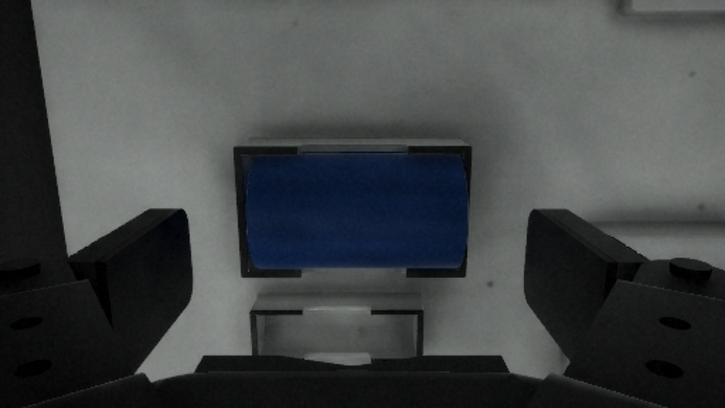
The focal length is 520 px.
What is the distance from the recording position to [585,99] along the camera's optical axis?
16.0 centimetres

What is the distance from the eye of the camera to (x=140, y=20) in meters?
0.155

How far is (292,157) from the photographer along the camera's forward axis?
5.67 inches

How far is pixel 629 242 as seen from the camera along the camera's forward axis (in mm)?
156

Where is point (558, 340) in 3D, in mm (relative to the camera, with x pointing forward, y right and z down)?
(98, 37, 26)

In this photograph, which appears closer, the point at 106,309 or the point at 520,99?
the point at 106,309

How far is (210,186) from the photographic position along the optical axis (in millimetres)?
167

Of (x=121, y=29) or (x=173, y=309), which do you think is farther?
(x=121, y=29)

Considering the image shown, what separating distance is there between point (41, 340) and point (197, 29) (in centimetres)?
13.1

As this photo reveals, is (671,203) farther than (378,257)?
Yes

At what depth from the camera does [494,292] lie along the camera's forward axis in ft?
0.575

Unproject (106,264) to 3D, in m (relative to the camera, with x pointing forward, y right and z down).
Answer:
(0.079, -0.039, 0.009)

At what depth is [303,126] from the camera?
162 millimetres

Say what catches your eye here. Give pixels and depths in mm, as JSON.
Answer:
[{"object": "thick blue cylinder", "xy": [429, 221], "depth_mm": 135}]

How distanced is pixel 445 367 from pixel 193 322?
0.144 metres

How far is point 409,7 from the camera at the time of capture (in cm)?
15.4
